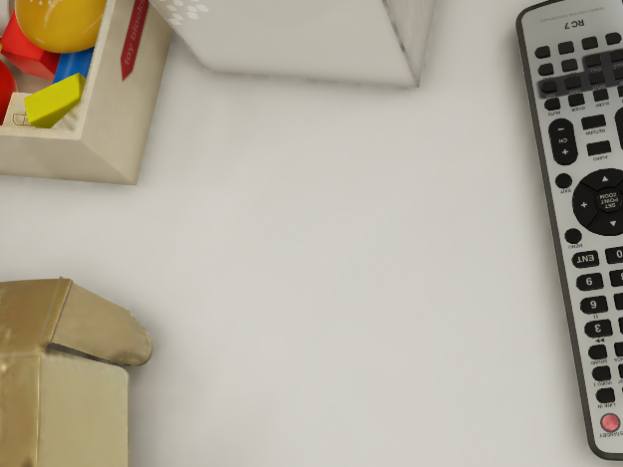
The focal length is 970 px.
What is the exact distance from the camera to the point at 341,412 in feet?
1.423

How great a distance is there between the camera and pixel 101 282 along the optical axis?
0.484m

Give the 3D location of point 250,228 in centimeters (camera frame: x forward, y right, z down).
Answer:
(47.2, -2.9, -0.2)

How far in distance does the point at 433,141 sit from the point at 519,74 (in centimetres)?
5.2

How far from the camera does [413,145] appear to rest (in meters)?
0.463

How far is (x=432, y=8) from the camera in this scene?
0.474 m

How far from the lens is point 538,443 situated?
40.9cm

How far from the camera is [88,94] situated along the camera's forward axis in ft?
1.458

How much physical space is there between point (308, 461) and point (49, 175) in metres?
0.201

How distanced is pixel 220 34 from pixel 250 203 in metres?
0.082

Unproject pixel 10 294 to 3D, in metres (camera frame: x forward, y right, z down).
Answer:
(0.444, -0.138, 0.028)

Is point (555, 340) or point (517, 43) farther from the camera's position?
point (517, 43)

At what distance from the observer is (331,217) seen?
463mm

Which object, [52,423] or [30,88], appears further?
[30,88]

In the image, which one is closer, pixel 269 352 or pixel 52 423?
pixel 52 423

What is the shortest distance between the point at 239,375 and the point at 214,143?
119mm

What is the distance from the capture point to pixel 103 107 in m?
0.455

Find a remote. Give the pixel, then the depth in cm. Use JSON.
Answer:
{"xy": [605, 132], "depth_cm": 41.8}
